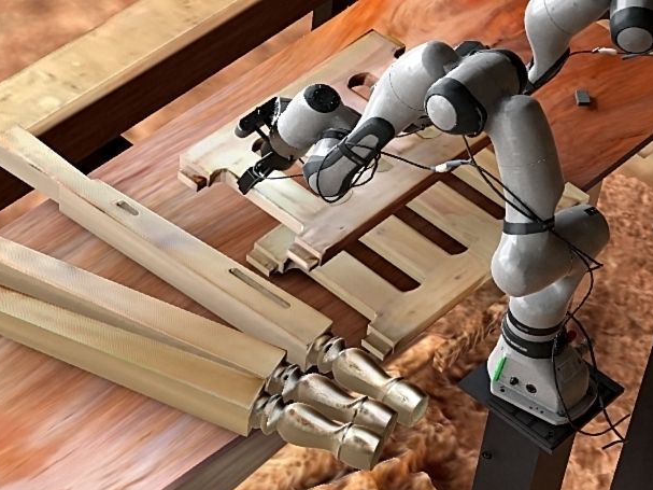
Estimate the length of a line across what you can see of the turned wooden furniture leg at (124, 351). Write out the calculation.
Actual size ≈ 10.5 cm
Edges: (113, 382), (132, 333)
Size in the image = √((132 - 113)² + (382 - 333)²) = 53 px
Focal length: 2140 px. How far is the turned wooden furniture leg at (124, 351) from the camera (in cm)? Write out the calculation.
Distance = focal length × actual size / size in the image = 2140 × 10.5 / 53 = 424.0 cm
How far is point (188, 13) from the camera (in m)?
4.875
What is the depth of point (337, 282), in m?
4.359
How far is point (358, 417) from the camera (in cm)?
408.2
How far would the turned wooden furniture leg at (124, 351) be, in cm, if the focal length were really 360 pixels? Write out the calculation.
Distance = focal length × actual size / size in the image = 360 × 10.5 / 53 = 71.3 cm
